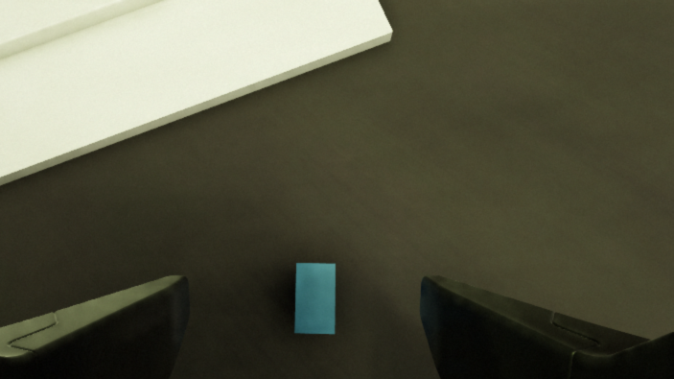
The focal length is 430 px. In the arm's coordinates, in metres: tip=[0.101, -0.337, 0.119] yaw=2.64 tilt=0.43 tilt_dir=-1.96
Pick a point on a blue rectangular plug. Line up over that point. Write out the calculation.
Blue rectangular plug: pixel (319, 293)
Going straight down, the gripper lands at: (309, 298)
Gap right in the picture ≈ 0.003 m
Gap up in the picture ≈ 0.001 m
Picture right, in the arm's axes = (cos(yaw), sin(yaw)) = (cos(2.64), sin(2.64)) = (-0.877, 0.481)
Picture up, in the arm's axes = (-sin(yaw), cos(yaw)) = (-0.481, -0.877)
Move = gap right * picture right + gap up * picture up = 0.003 * (-0.877, 0.481) + 0.001 * (-0.481, -0.877) = (-0.003, 0.001) m
New position = tip + move = (0.101, -0.337) + (-0.003, 0.001) = (0.098, -0.336) m
Distance to move = sqrt((-0.003)^2 + 0.001^2) = 0.003 m
Lined up to begin with (within 0.02 m)? 0.003 < 0.02, so yes
